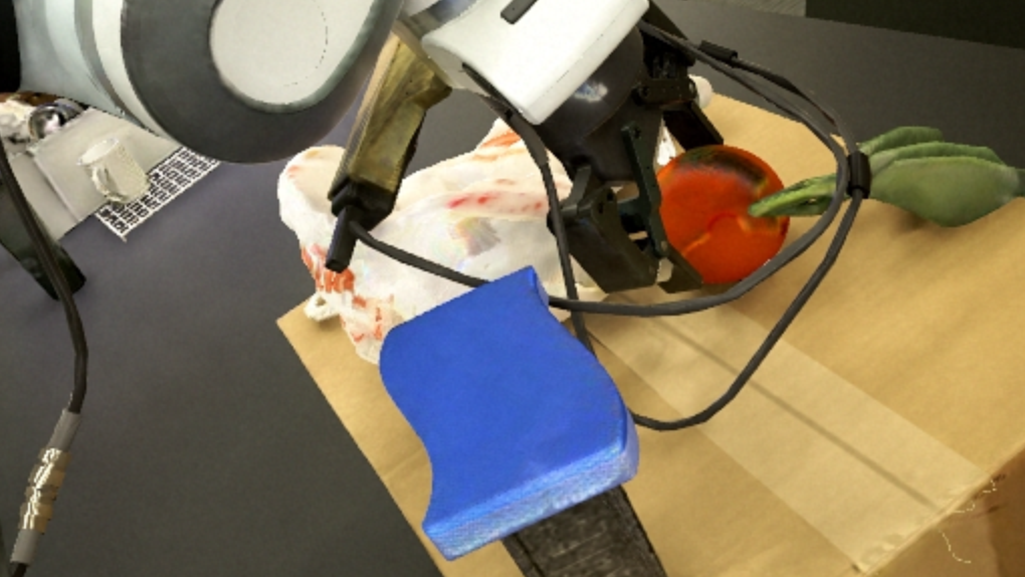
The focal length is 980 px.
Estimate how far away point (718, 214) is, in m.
0.516
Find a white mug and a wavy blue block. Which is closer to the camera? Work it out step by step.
White mug: pixel (119, 187), depth ≈ 178.8 cm
Wavy blue block: pixel (477, 376), depth ≈ 34.3 cm
Depths: 34.3 < 178.8
Closer to the camera: wavy blue block
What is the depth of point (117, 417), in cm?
127.3
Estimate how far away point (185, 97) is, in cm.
32.1
